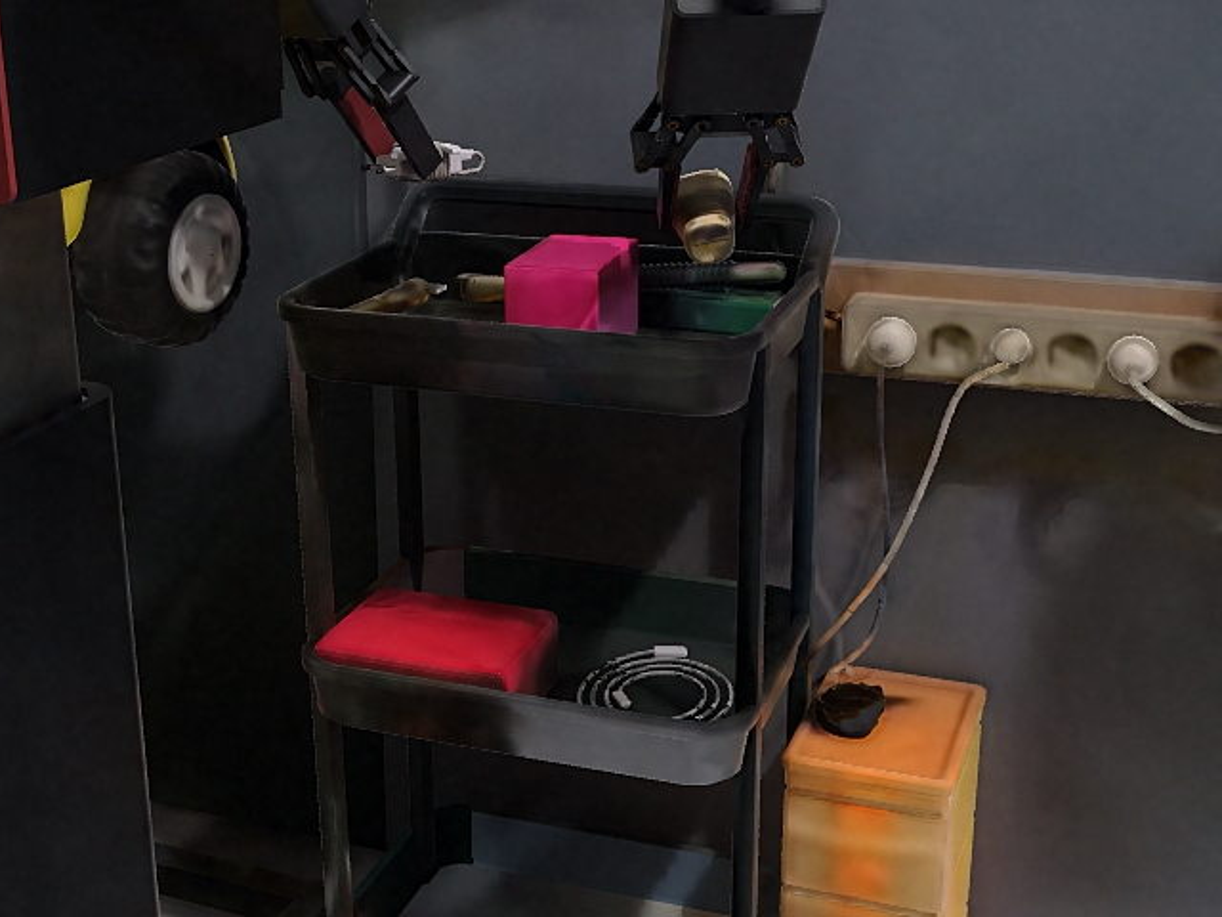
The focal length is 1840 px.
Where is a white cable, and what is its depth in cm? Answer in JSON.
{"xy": [669, 652], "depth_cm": 154.8}
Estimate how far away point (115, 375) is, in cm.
181.4
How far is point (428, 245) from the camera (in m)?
1.560
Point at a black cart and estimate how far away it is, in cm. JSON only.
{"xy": [455, 849], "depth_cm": 177.0}
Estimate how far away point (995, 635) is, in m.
1.533
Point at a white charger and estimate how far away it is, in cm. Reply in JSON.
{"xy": [451, 157], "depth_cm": 140.7}
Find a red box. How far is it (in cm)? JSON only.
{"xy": [545, 667], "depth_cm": 148.0}
